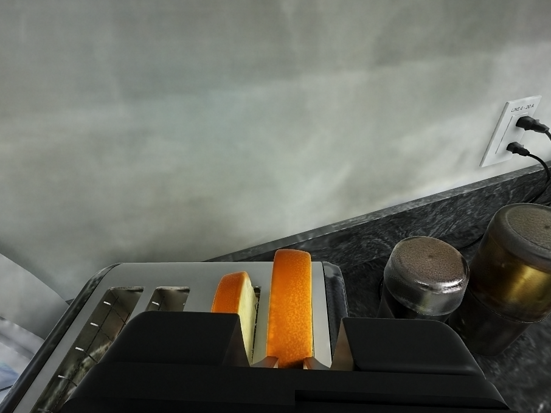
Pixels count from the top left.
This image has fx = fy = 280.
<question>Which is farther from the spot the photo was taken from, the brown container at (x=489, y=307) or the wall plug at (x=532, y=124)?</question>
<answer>wall plug</answer>
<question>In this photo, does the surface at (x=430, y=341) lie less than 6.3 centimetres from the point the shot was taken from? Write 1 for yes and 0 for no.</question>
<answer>1</answer>
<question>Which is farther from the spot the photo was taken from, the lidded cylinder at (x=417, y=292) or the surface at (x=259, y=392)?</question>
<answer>lidded cylinder at (x=417, y=292)</answer>
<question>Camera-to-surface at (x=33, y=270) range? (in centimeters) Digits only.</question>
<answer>33.4</answer>
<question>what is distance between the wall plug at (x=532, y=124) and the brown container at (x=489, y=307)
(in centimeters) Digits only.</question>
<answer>31.0</answer>
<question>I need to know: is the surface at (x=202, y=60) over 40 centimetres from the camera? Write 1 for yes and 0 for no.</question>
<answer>0</answer>
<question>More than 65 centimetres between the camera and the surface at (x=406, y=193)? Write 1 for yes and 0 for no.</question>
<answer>0</answer>
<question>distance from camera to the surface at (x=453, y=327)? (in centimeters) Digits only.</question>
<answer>39.0</answer>
